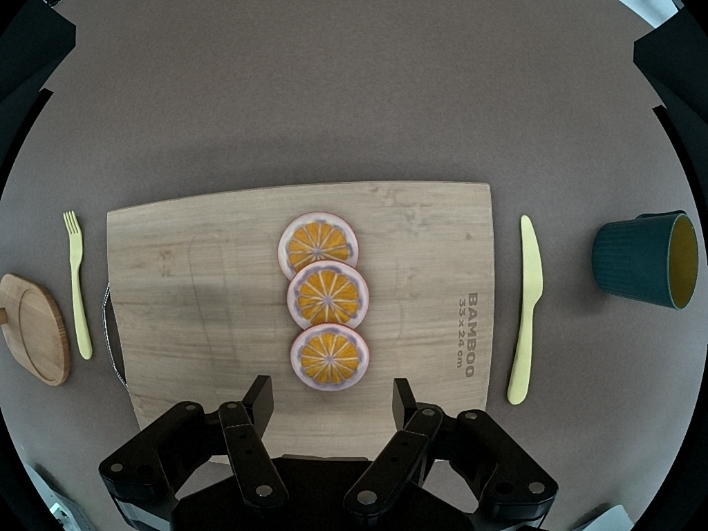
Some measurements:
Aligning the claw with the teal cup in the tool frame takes 0.248 metres to the right and 0.083 metres up.
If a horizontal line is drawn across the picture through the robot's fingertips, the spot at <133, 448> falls below it.
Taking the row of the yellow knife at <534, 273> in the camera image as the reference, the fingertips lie below it.
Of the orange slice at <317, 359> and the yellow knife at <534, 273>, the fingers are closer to the orange slice.
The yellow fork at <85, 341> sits 0.277 metres from the gripper's fingertips.
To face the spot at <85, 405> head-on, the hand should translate 0.319 metres to the left and 0.102 metres down.
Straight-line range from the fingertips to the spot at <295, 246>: 0.097 metres.
